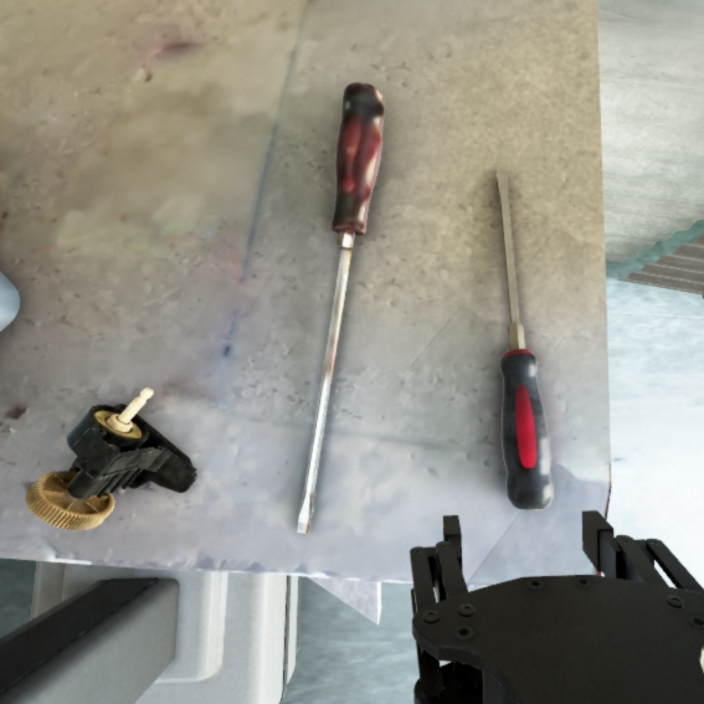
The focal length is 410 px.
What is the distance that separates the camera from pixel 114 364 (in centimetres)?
33.3

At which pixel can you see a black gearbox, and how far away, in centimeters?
(102, 464), 27.4 centimeters

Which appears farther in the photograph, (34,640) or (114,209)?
(34,640)

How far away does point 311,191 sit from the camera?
320 millimetres

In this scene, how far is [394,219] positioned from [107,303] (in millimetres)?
212

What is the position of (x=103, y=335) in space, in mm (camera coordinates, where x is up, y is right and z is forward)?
(13, -163, 336)

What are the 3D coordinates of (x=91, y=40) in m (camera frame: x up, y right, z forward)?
(0.240, -0.188, 0.361)

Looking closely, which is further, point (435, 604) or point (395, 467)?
point (395, 467)

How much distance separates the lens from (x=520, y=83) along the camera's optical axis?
298 millimetres

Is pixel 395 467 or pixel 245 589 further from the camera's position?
pixel 245 589

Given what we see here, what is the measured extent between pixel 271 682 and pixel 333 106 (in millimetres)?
1093

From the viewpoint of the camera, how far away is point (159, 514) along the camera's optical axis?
1.043 ft

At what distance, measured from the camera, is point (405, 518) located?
0.943 feet

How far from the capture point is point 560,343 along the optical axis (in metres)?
0.277

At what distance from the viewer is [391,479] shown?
0.956ft

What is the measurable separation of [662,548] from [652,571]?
1.8 centimetres

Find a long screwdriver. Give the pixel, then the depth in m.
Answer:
(360, 108), 0.282 m

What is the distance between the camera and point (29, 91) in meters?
0.364

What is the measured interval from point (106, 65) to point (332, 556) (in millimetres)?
400
